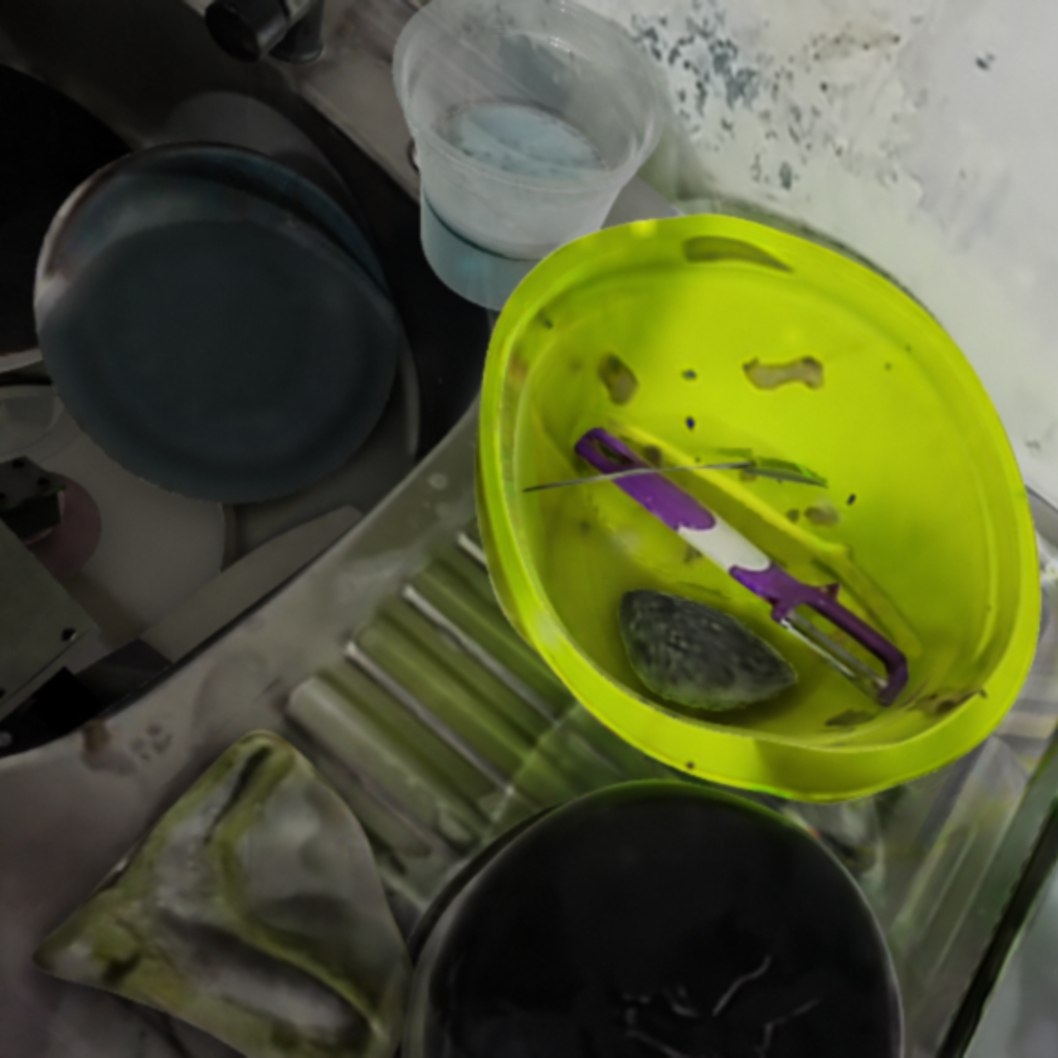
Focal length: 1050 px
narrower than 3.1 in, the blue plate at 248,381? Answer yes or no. no
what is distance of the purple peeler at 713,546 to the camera around 17.7 in
